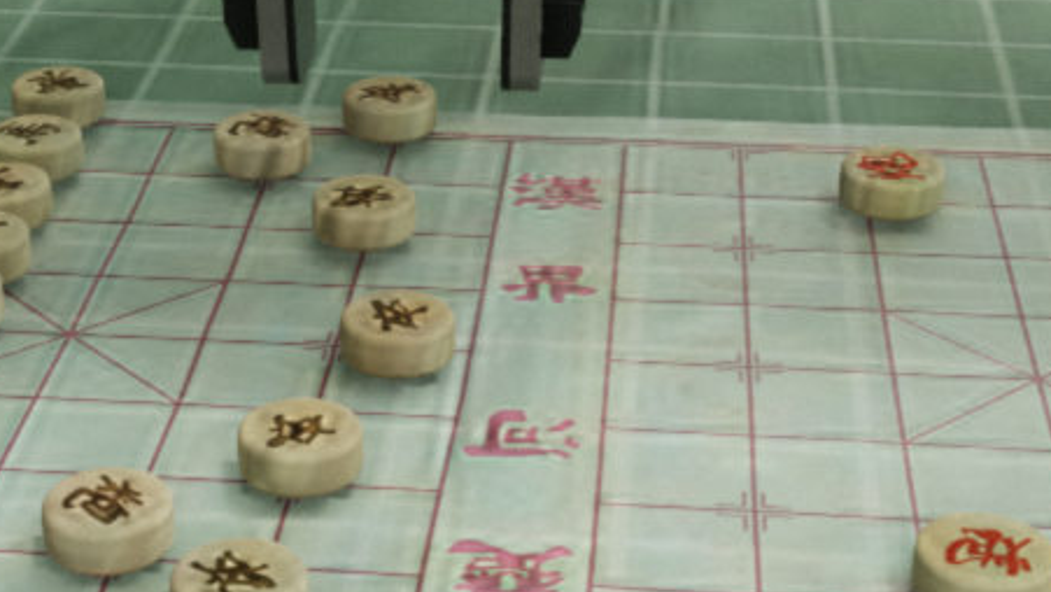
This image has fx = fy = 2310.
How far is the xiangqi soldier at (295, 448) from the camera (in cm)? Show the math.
Physical size ≈ 2.5 cm
Opposite edges: (237, 448), (362, 448)
Size in pixels = 362 − 237 = 125 px
Distance = focal length × physical size ÷ size in pixels = 2310 × 2.5 ÷ 125 = 46.2 cm
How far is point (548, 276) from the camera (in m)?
0.543
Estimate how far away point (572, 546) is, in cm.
44.2
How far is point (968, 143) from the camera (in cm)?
60.4
